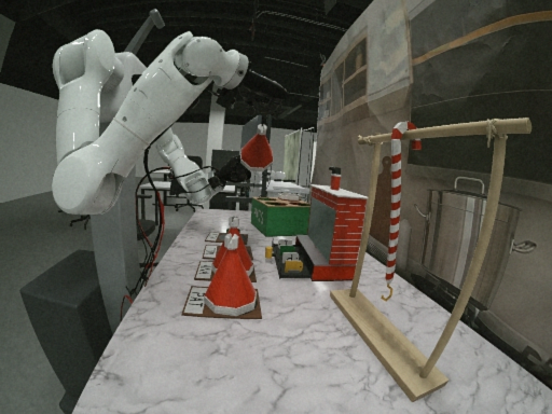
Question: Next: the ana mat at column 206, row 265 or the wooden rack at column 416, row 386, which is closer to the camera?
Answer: the wooden rack

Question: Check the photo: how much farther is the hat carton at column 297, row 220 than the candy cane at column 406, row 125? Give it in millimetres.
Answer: ~689 millimeters

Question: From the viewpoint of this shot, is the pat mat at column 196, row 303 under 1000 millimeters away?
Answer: yes

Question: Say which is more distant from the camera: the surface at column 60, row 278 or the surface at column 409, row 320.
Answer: the surface at column 60, row 278

